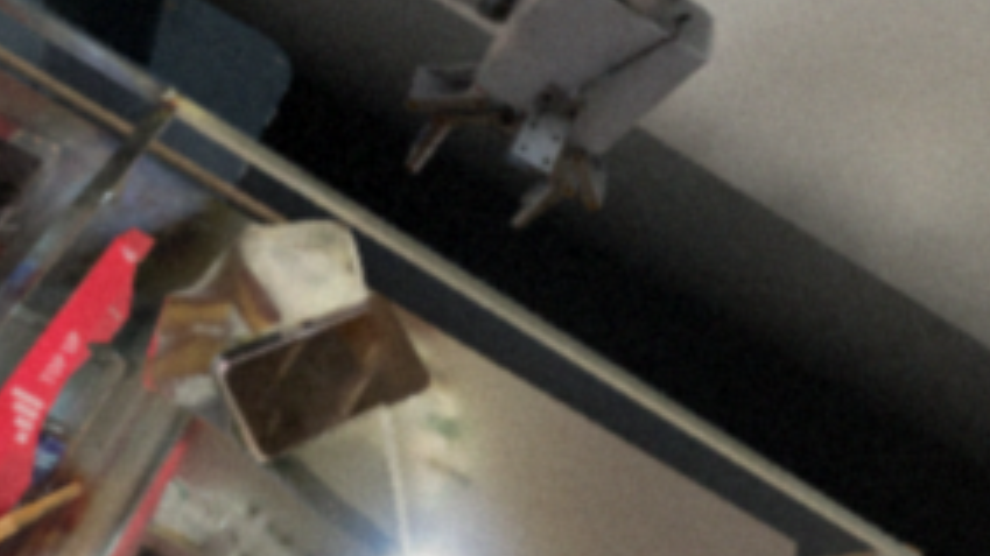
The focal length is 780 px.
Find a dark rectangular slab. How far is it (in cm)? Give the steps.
Location: (288, 382)
Opposite edges: (297, 322), (342, 426)
Span in pixels = √((342 - 297)² + (426 - 322)²) = 113 px
Physical span ≈ 8.7 cm
Depth = focal length · physical span / span in pixels = 780 · 8.7 / 113 = 60.1 cm
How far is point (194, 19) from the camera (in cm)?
134.8
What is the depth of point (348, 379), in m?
0.603
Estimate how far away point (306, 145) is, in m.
1.671
